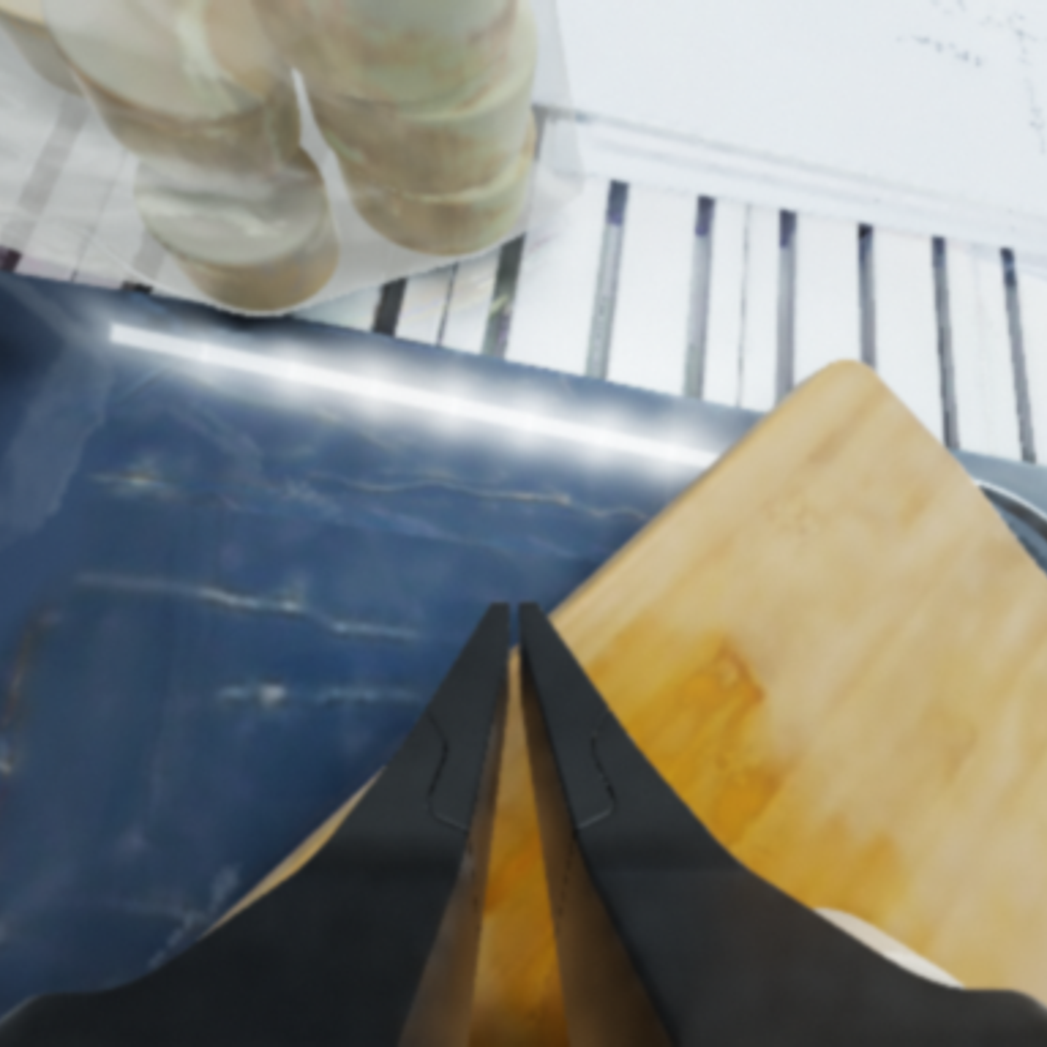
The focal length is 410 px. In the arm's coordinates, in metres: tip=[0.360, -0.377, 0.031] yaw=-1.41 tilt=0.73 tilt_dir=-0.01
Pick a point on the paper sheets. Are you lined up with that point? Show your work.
Paper sheets: at (628, 162)
Where the gripper would land, going straight down: (496, 612)
Offset right in the picture ≈ 0.056 m
Offset up in the picture ≈ 0.188 m
Picture right, in the arm's axes = (cos(yaw), sin(yaw)) = (cos(-1.41), sin(-1.41)) = (0.160, -0.987)
Picture up, in the arm's axes = (-sin(yaw), cos(yaw)) = (0.987, 0.160)
Move = offset right · picture right + offset up · picture up = 0.056 · (0.160, -0.987) + 0.188 · (0.987, 0.160) = (0.195, -0.025) m
Goal = tip + move = (0.360, -0.377) + (0.195, -0.025) = (0.555, -0.402) m
Distance to move = √(0.195² + (-0.025)²) = 0.197 m
Lined up (within 0.02 m)? 0.197 ≥ 0.02, so no
